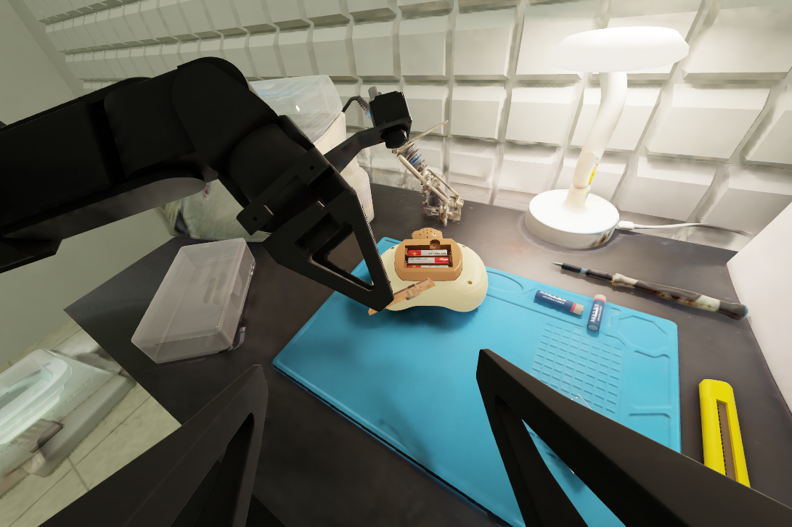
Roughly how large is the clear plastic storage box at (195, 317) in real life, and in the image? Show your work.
Actual size: about 16.8 cm
Opposite edges: (172, 360), (238, 238)
Size in the image = sqrt((238 - 172)^2 + (360 - 238)^2) = 139 px
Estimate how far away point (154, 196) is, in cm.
23.9
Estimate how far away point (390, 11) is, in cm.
42.9
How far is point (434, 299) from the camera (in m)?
0.33
